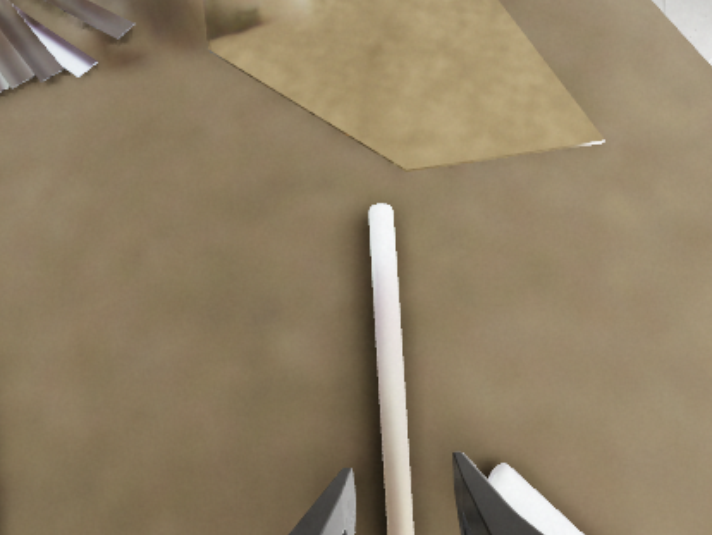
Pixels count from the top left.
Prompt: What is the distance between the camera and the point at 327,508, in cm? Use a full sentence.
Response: Looking through the camera, the point at 327,508 is about 7.6cm away.

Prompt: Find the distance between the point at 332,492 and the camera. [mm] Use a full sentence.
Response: The point at 332,492 is at a depth of 83mm.

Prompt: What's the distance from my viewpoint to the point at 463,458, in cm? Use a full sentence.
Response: The point at 463,458 appears at a camera distance of 8.5cm.

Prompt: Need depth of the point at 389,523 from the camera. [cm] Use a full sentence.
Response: Relative to the camera, the point at 389,523 sits at a depth of 11.5cm.

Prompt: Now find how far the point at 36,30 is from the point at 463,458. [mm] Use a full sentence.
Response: The 3D distance between the point at 463,458 and the point at 36,30 comes to 351mm.

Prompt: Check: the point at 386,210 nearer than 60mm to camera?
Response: No.

